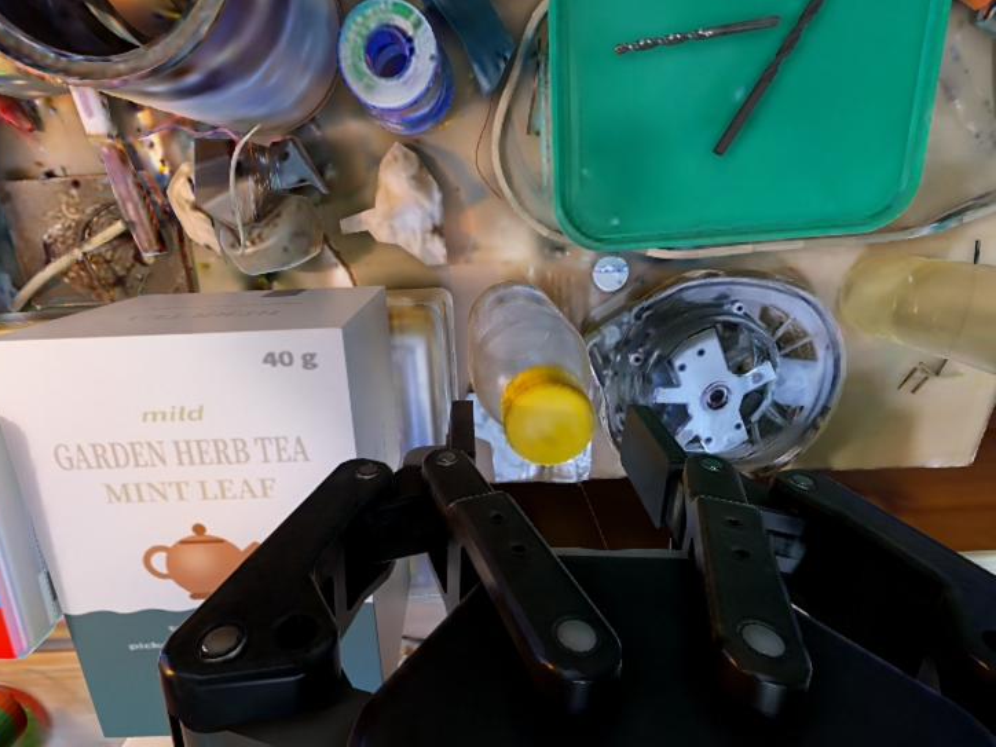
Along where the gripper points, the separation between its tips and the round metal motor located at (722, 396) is 9.8 cm.
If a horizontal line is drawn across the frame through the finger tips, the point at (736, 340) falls above it.
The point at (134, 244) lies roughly 27.0 cm from the fingertips.
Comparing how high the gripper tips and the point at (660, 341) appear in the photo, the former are lower.
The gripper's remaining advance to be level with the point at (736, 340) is 12.5 cm.
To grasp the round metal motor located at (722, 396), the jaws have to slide right.
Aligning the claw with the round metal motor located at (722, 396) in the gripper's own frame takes 11.3 cm right and 3.1 cm down.
